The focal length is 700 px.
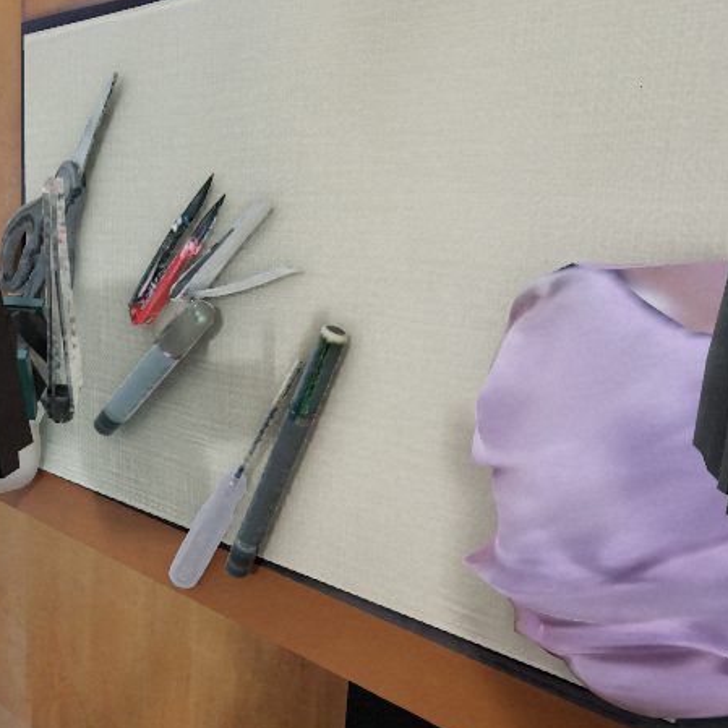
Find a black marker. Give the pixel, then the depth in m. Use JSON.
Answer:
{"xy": [269, 500], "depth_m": 0.359}

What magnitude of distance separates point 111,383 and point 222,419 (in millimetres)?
103

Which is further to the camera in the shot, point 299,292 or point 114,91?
point 114,91

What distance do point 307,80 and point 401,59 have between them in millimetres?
53

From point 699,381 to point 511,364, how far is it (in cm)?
5.4

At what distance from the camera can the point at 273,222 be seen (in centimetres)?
35.7

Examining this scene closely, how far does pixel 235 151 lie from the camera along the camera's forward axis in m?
0.367

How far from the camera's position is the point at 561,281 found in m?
0.218

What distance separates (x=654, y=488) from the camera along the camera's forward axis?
21.2 centimetres

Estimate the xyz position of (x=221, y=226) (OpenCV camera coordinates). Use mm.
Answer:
(-78, -75, 379)

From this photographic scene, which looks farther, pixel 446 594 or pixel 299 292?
pixel 299 292

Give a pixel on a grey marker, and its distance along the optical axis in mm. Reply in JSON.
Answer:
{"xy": [141, 376], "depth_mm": 401}

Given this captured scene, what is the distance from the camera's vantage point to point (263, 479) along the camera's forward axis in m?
0.357

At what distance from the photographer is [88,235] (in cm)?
44.9

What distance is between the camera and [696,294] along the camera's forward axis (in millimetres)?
215

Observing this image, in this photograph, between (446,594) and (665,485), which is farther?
(446,594)

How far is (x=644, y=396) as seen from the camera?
21.2 centimetres

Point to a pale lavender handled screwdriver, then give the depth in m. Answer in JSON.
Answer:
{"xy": [229, 496], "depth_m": 0.372}

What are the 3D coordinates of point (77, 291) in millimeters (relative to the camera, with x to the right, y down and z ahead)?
(-191, -49, 462)

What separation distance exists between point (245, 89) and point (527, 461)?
0.247 meters
